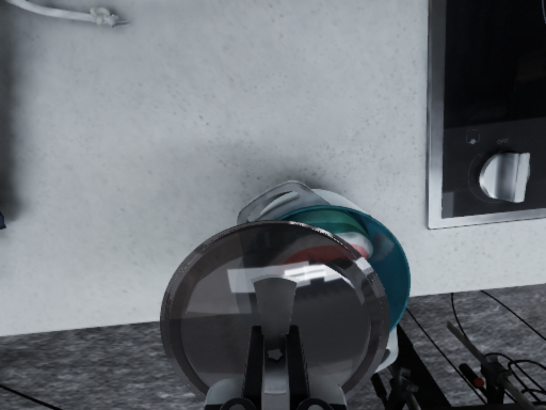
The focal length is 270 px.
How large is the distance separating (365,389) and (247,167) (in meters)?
1.554

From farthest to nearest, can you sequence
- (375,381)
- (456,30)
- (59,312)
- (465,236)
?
(375,381) → (59,312) → (465,236) → (456,30)

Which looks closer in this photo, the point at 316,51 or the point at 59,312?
the point at 316,51

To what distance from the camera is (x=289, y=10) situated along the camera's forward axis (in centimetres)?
21.1

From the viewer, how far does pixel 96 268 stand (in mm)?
264

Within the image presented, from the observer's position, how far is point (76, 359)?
134.3 cm

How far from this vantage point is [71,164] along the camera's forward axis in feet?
0.790

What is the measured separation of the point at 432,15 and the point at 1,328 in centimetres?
48.7

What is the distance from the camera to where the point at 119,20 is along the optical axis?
20.9 centimetres

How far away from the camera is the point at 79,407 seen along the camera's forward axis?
141.3cm

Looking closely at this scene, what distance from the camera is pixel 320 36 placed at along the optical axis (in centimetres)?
21.5

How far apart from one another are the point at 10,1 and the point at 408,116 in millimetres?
302

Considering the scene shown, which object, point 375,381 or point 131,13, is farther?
point 375,381

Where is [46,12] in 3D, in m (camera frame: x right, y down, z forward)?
(-0.169, -0.144, 0.204)

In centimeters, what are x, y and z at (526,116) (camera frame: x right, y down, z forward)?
(20.6, -7.2, 22.3)

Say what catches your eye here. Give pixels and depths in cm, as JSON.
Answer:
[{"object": "stove knob", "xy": [493, 176], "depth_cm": 22.9}]

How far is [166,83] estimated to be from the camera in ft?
0.736

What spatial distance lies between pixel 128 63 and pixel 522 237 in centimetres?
37.6
